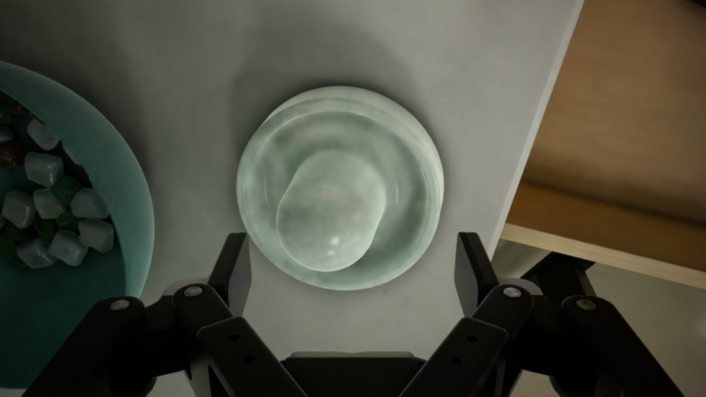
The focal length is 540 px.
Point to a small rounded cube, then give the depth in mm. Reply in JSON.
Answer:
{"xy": [82, 198], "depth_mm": 286}

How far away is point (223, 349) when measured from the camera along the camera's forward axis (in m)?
0.120

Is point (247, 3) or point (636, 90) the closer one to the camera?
point (247, 3)

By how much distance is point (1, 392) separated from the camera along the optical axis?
0.376 m

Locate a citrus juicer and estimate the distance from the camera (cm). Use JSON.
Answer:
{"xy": [382, 185], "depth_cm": 25.3}

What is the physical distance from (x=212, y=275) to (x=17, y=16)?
0.199 metres

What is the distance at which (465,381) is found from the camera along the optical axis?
4.38 inches

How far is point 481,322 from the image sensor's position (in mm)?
130

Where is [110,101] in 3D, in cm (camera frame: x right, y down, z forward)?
(-12.5, -5.0, 27.8)

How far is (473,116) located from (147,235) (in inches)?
6.49

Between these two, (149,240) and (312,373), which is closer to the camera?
(312,373)

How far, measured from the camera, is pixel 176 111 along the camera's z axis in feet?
0.899

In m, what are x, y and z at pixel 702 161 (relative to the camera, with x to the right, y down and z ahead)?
(0.262, -0.028, 0.403)

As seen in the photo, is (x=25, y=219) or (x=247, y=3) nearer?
(x=247, y=3)

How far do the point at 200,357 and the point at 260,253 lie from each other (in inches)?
6.69

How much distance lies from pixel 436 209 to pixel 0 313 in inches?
10.07

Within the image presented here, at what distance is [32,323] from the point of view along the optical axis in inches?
12.10

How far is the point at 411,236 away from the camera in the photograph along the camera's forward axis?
0.266m

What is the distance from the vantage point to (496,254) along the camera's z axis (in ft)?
4.022
